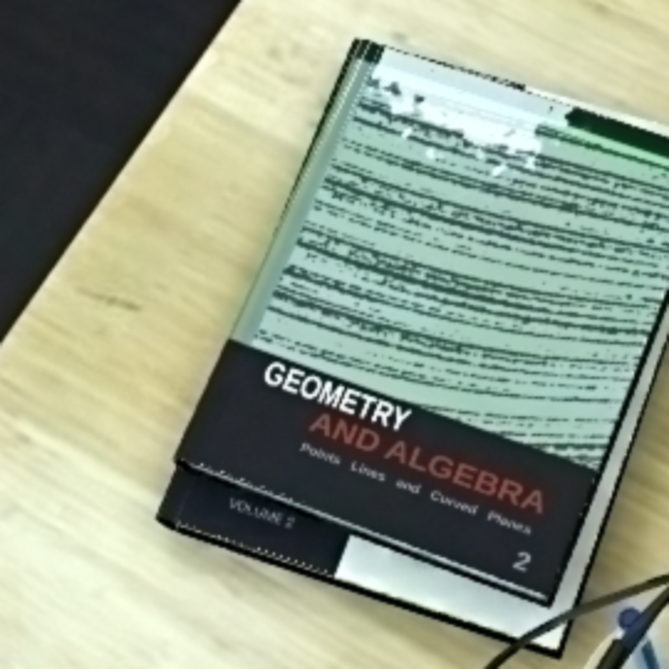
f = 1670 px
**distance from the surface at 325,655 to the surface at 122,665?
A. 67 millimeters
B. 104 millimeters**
B

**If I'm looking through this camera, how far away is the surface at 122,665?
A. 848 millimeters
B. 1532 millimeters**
A

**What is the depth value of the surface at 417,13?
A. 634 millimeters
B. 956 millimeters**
B

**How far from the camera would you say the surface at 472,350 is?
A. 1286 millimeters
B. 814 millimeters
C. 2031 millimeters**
B

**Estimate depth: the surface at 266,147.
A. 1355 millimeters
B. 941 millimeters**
B

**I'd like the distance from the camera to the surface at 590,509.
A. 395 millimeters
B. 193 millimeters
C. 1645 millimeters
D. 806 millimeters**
D

